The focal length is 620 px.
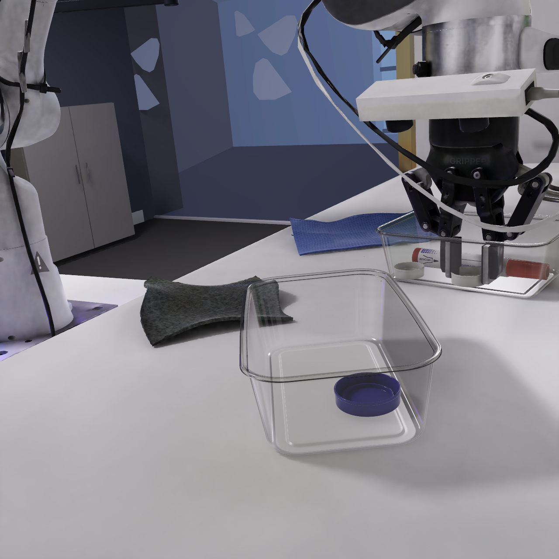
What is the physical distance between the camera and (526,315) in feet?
1.654

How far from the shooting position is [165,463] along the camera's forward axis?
13.68 inches

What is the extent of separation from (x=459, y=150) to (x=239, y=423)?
31.9 centimetres

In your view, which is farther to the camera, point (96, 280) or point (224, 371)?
point (96, 280)

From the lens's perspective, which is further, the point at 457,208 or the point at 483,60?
the point at 457,208

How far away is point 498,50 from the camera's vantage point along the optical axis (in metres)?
0.483

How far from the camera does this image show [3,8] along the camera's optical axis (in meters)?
0.770

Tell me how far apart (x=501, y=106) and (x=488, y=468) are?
24.9 centimetres

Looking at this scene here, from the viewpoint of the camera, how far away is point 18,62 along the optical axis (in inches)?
30.00

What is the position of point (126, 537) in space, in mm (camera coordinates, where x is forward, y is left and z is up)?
(291, 72, -122)

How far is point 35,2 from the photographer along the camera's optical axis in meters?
0.690

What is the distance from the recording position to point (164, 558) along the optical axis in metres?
0.275

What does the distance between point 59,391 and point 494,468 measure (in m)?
0.300

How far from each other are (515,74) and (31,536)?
416 mm

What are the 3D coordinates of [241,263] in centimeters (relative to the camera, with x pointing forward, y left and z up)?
(73.3, 4.5, 1.8)

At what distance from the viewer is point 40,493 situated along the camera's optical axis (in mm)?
330

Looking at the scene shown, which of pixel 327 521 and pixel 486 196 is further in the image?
pixel 486 196
